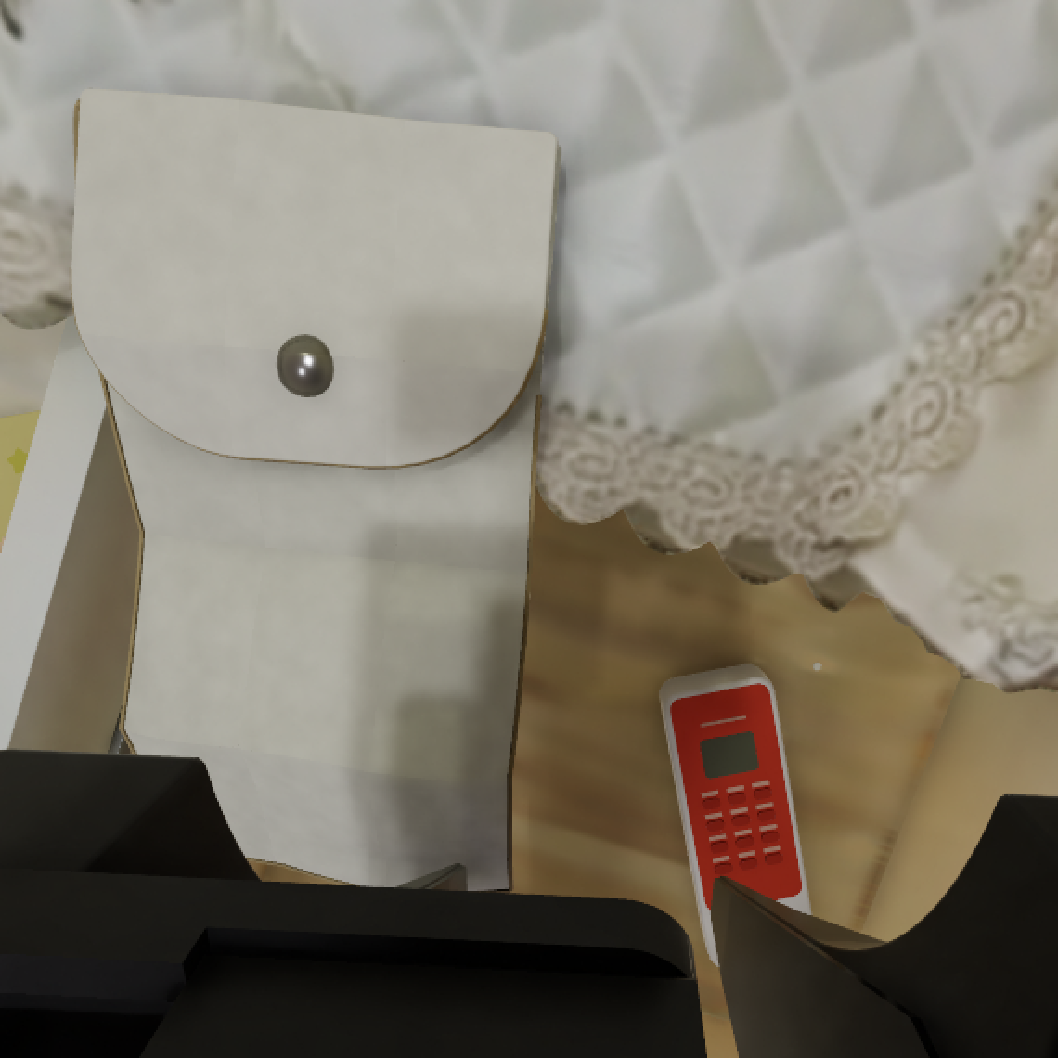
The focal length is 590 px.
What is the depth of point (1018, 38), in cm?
12.7
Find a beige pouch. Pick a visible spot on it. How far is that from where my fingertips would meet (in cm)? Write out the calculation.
Where the fingertips would meet: pixel (589, 886), depth ≈ 13.8 cm
Beige pouch: pixel (284, 331), depth ≈ 11.4 cm
Forward = object depth - fingertip depth = 11.4 - 13.8 = -2.4 cm
Right of the fingertips ≈ -5.9 cm
Down from the fingertips ≈ -12.5 cm
Distance = √(forward² + right² + down²) = √((-2.4)² + (-5.9)² + (-12.5)²) = 14.0 cm
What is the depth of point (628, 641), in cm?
27.1
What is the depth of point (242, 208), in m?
0.112
